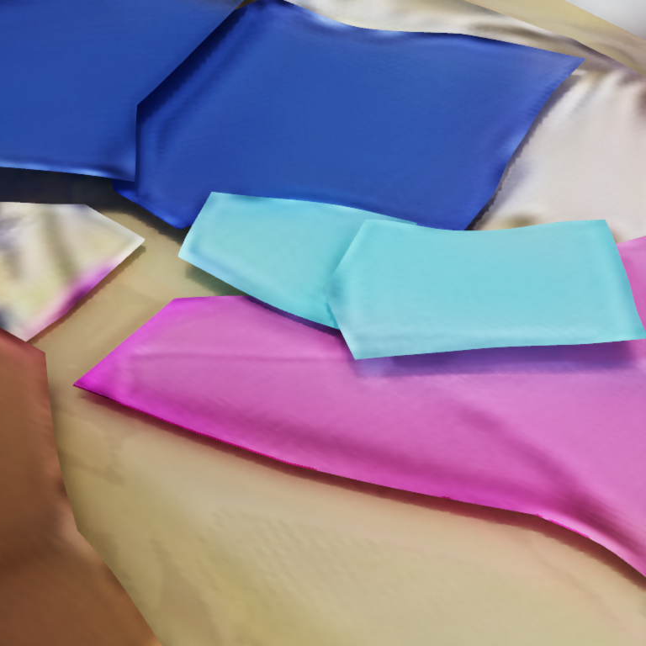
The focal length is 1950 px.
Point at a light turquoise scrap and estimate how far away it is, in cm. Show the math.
Position in the image: (559, 283)
Opposite edges: (322, 292), (625, 271)
Span in the image = sqrt((625 - 322)^2 + (292 - 271)^2) = 304 px
True span: about 5.2 cm
Depth = focal length * true span / span in the image = 1950 * 5.2 / 304 = 33.4 cm
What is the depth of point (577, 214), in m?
0.371
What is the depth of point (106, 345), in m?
0.323
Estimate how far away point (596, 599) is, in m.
0.282
